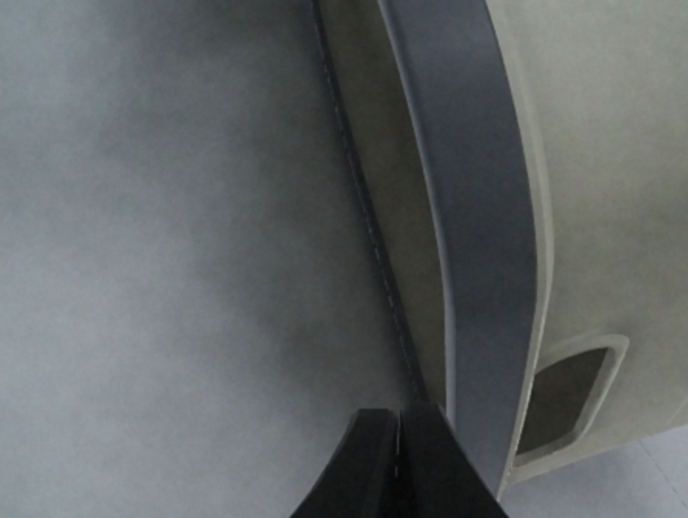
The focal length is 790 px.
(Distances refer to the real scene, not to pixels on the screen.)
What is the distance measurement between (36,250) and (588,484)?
31.4 centimetres

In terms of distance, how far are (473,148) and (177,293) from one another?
7.03 inches

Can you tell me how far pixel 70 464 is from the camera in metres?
0.225

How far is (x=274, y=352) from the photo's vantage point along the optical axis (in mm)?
306

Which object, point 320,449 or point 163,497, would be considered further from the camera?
point 320,449

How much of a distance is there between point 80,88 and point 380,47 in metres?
0.199

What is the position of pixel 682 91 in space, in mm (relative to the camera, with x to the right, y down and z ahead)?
(58, -29, 134)

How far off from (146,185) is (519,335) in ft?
0.612

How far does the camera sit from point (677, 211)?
146 millimetres

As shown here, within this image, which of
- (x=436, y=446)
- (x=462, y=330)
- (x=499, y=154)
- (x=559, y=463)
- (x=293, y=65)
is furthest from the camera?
(x=293, y=65)

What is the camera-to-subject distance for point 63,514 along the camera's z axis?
0.217m

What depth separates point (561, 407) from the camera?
336mm

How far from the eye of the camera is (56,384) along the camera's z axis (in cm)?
23.4

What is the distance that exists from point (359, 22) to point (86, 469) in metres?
0.317

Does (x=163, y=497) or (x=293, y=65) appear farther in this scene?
(x=293, y=65)

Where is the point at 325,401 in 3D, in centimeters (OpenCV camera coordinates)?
(-0.7, 5.6, 31.3)

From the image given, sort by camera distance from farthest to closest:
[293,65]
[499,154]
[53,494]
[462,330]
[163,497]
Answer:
1. [293,65]
2. [163,497]
3. [53,494]
4. [462,330]
5. [499,154]

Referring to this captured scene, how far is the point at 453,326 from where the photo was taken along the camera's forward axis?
152mm

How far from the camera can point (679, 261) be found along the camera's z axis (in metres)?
0.160

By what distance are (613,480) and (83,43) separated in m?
0.359

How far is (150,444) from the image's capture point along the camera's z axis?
0.808 feet

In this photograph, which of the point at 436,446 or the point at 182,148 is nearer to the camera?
the point at 436,446

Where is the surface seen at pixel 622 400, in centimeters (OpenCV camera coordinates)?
(8.1, 4.1, 23.1)
